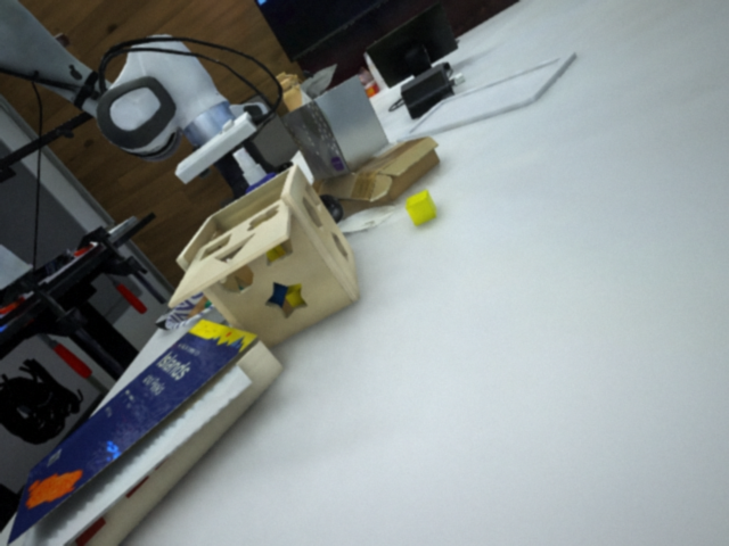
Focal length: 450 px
Input: Tell me the depth offset from the grey box seen at column 335, row 146 to the black electronic box seen at column 427, row 89.
[1] 0.663 m
[2] 0.335 m
[3] 0.170 m
[4] 1.312 m
Output: 2
Input: Could you tell me how far apart the grey box seen at column 335, row 146 and the white papers seen at column 129, row 471 really are?
[1] 0.824 m
[2] 0.546 m
Output: 2
Input: Find the depth of the white papers seen at column 129, row 471.
[1] 0.527 m
[2] 1.083 m
[3] 0.756 m
[4] 0.368 m
Output: 4
Input: How far is the white rectangular panel seen at column 452, row 116 from me, looking through this camera?
[1] 0.914 m
[2] 2.521 m
[3] 1.518 m
[4] 4.186 m
Output: 1
Input: What distance is pixel column 481, row 485 from the camera at?
[1] 0.118 m
[2] 0.248 m
Output: 2
Input: Need the closer of the brown cardboard seen at column 410, row 162 and pixel column 620, row 166 to the camera.
[1] the brown cardboard seen at column 410, row 162
[2] pixel column 620, row 166
Output: 2
Input: Depth check: which is nearer the camera, pixel column 571, row 461 or pixel column 106, row 423?
[1] pixel column 571, row 461
[2] pixel column 106, row 423
Output: 1
Input: Quick one: depth of pixel column 236, row 113?
[1] 0.693 m
[2] 0.426 m
Output: 1
